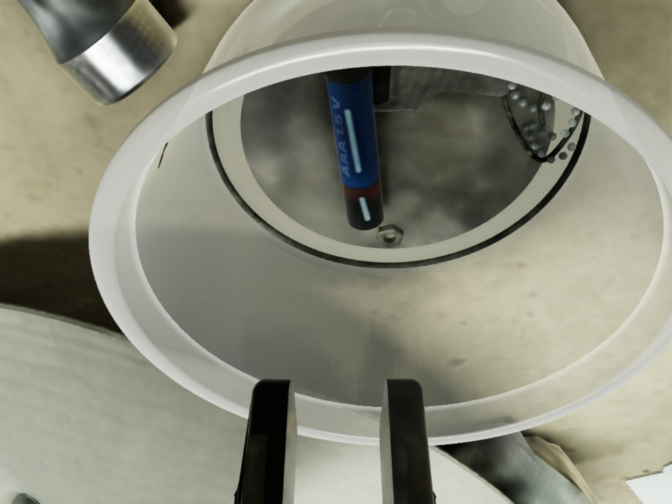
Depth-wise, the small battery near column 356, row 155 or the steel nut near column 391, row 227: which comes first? the small battery
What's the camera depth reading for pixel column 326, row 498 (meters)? around 0.202 metres
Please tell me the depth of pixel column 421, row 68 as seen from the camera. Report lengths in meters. around 0.153 metres
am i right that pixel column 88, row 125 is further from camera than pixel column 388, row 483 yes
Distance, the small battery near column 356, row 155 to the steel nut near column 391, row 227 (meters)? around 0.036 metres
